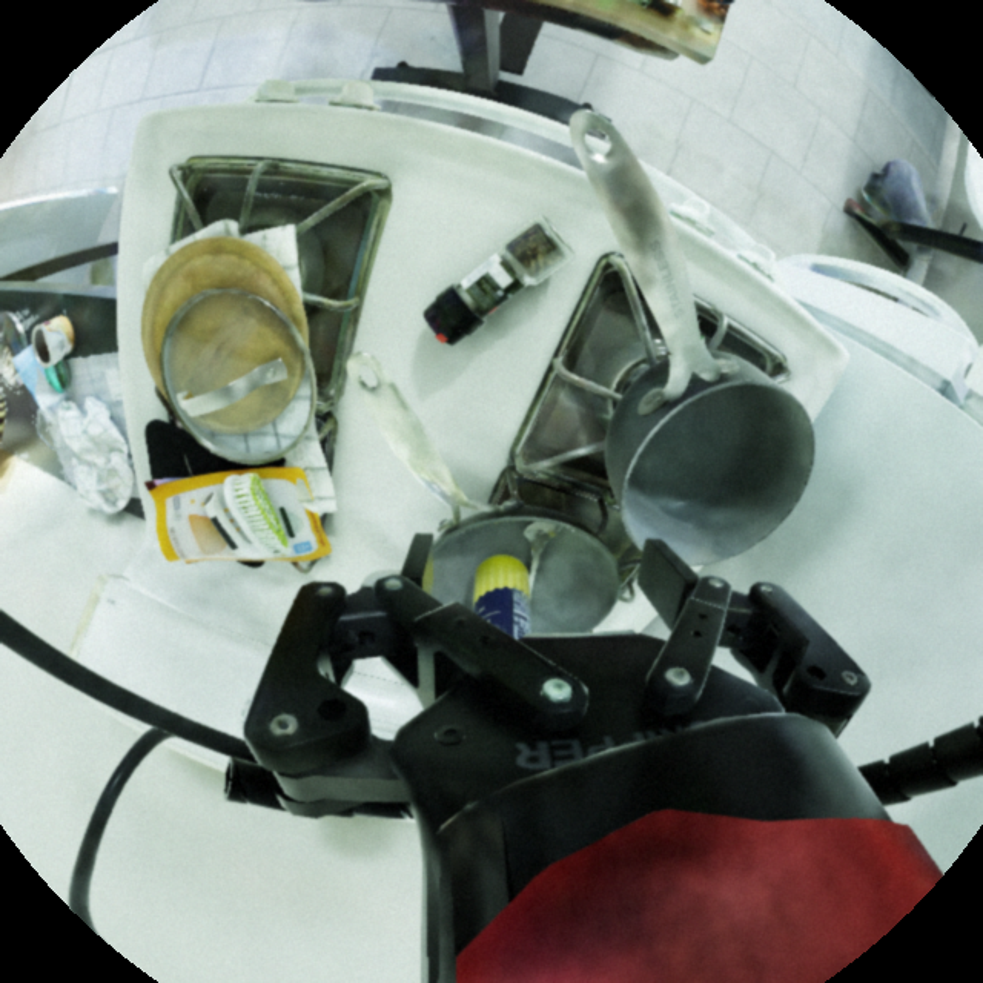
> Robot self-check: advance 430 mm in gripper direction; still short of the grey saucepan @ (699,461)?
No
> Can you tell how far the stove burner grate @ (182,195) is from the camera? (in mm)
204 mm
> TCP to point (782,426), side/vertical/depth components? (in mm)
Right 233 mm / up 42 mm / forward 117 mm
